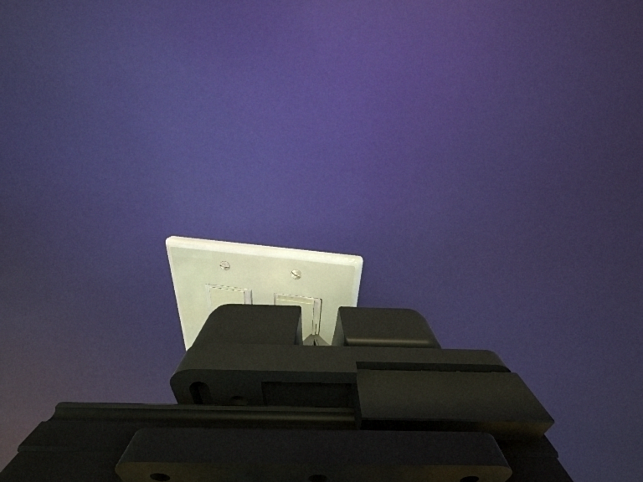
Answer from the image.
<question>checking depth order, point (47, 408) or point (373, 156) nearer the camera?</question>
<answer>Point (373, 156).</answer>
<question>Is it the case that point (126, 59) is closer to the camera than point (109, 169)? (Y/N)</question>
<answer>Y.</answer>
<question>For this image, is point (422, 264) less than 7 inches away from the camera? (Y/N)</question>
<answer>Y.</answer>
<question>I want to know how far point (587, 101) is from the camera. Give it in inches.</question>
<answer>4.0 inches.</answer>
